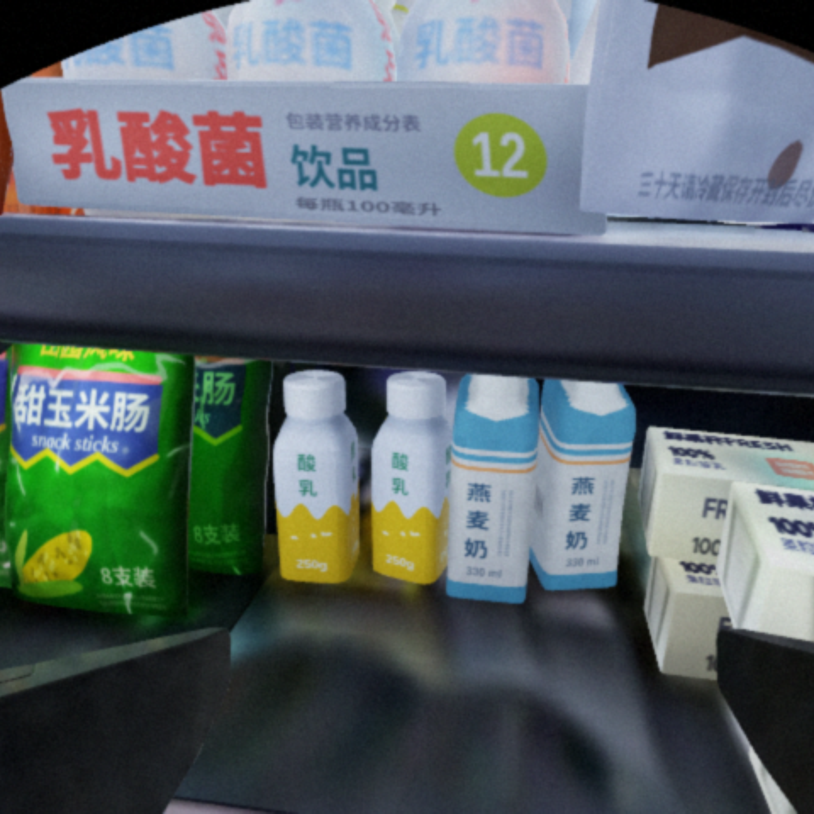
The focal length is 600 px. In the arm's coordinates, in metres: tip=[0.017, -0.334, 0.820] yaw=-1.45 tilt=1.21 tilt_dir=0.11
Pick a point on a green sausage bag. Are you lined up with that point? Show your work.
Green sausage bag: pixel (70, 443)
Going straight down, the gripper lands: below the picture
Offset right in the picture ≈ -0.211 m
Offset up in the picture ≈ 0.222 m
Picture right, in the arm's axes = (cos(yaw), sin(yaw)) = (cos(-1.45), sin(-1.45)) = (0.121, -0.993)
Picture up, in the arm's axes = (-sin(yaw), cos(yaw)) = (0.993, 0.121)
Move = offset right · picture right + offset up · picture up = -0.211 · (0.121, -0.993) + 0.222 · (0.993, 0.121) = (0.195, 0.236) m
New position = tip + move = (0.017, -0.334) + (0.195, 0.236) = (0.212, -0.098) m
Length of the move = √(0.195² + 0.236²) = 0.306 m
Lined up (within 0.02 m)? 0.306 ≥ 0.02, so no
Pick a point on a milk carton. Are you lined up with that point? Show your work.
Milk carton: pixel (484, 441)
Going straight down, the gripper lands: below the picture
Offset right in the picture ≈ 0.018 m
Offset up in the picture ≈ 0.232 m
Picture right, in the arm's axes = (cos(yaw), sin(yaw)) = (cos(-1.45), sin(-1.45)) = (0.121, -0.993)
Picture up, in the arm's axes = (-sin(yaw), cos(yaw)) = (0.993, 0.121)
Move = offset right · picture right + offset up · picture up = 0.018 · (0.121, -0.993) + 0.232 · (0.993, 0.121) = (0.233, 0.010) m
New position = tip + move = (0.017, -0.334) + (0.233, 0.010) = (0.250, -0.324) m
Length of the move = √(0.233² + 0.010²) = 0.233 m
Lined up (within 0.02 m)? 0.233 ≥ 0.02, so no
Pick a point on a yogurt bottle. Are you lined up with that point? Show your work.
Yogurt bottle: pixel (323, 472)
Going straight down, the gripper lands: below the picture
Offset right in the picture ≈ -0.076 m
Offset up in the picture ≈ 0.243 m
Picture right, in the arm's axes = (cos(yaw), sin(yaw)) = (cos(-1.45), sin(-1.45)) = (0.121, -0.993)
Picture up, in the arm's axes = (-sin(yaw), cos(yaw)) = (0.993, 0.121)
Move = offset right · picture right + offset up · picture up = -0.076 · (0.121, -0.993) + 0.243 · (0.993, 0.121) = (0.232, 0.105) m
New position = tip + move = (0.017, -0.334) + (0.232, 0.105) = (0.249, -0.229) m
Length of the move = √(0.232² + 0.105²) = 0.255 m
Lined up (within 0.02 m)? 0.255 ≥ 0.02, so no
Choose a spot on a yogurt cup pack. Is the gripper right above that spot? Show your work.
Yogurt cup pack: pixel (697, 467)
Going straight down, the gripper lands: below the picture
Offset right in the picture ≈ 0.133 m
Offset up in the picture ≈ 0.210 m
Picture right, in the arm's axes = (cos(yaw), sin(yaw)) = (cos(-1.45), sin(-1.45)) = (0.121, -0.993)
Picture up, in the arm's axes = (-sin(yaw), cos(yaw)) = (0.993, 0.121)
Move = offset right · picture right + offset up · picture up = 0.133 · (0.121, -0.993) + 0.210 · (0.993, 0.121) = (0.225, -0.107) m
New position = tip + move = (0.017, -0.334) + (0.225, -0.107) = (0.242, -0.441) m
Length of the move = √(0.225² + (-0.107)²) = 0.249 m
Lined up (within 0.02 m)? 0.249 ≥ 0.02, so no
